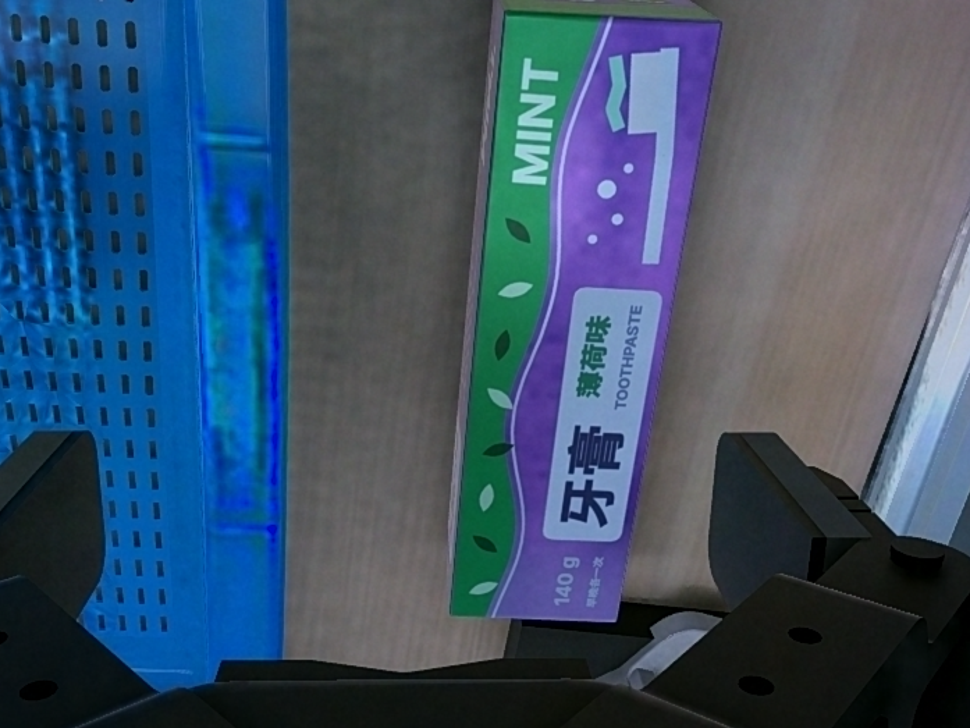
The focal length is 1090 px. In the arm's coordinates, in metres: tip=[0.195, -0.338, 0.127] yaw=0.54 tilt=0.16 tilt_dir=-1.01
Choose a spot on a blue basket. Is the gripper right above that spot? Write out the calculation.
Blue basket: at (202, 230)
Spot straight below the gripper: (413, 153)
Error right in the picture: about -0.043 m
Error up in the picture: about 0.010 m (measured in the arm's xy plane; from this camera angle, the point appears below the landing spot)
Picture right, in the arm's axes = (cos(yaw), sin(yaw)) = (cos(0.54), sin(0.54)) = (0.858, 0.514)
Picture up, in the arm's axes = (-sin(yaw), cos(yaw)) = (-0.514, 0.858)
Move = error right * picture right + error up * picture up = -0.043 * (0.858, 0.514) + 0.010 * (-0.514, 0.858) = (-0.042, -0.014) m
Target = tip + move = (0.195, -0.338) + (-0.042, -0.014) = (0.153, -0.352) m
Length of the move = sqrt((-0.042)^2 + (-0.014)^2) = 0.044 m
Lined up (within 0.02 m)? 0.044 >= 0.02, so no
